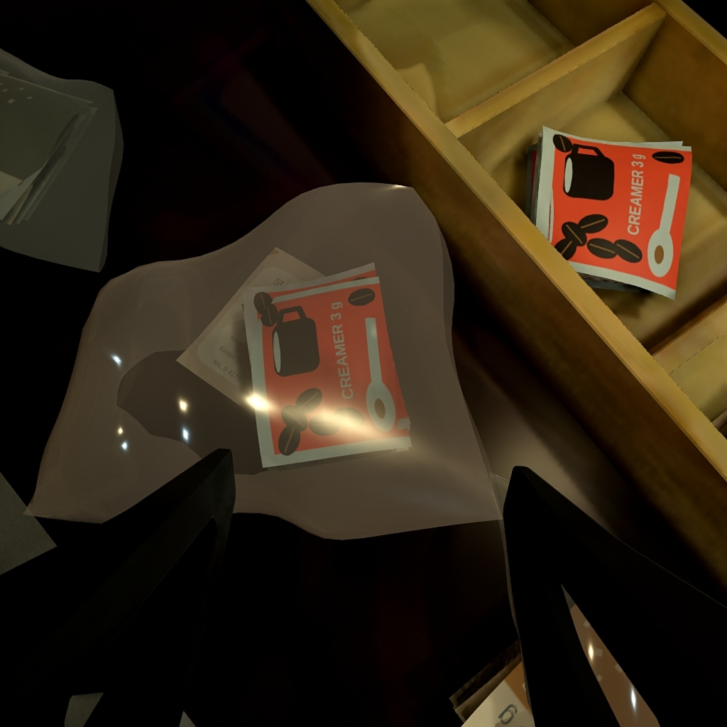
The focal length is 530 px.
**I'd like the distance from the camera to point 140,201.
A: 24.0cm
B: 10.2cm
C: 15.7cm
D: 6.7cm**
A

**Quick one: depth of point 433,114?
A: 30.2cm
B: 48.1cm
C: 18.9cm**
C

**How much distance separates the camera from point 500,104?
A: 10.4cm
B: 19.2cm
C: 5.6cm**
B

**From the camera's viewpoint, is point 299,687 closer in than point 345,75?
A: No
B: Yes**
B

**How far does point 500,220 lie from the point of view of this shot?
A: 74.9cm
B: 8.6cm
C: 36.4cm
D: 17.6cm**
D

**how far point 433,114 from point 345,75
A: 13.2cm
B: 4.8cm
C: 8.0cm**
B

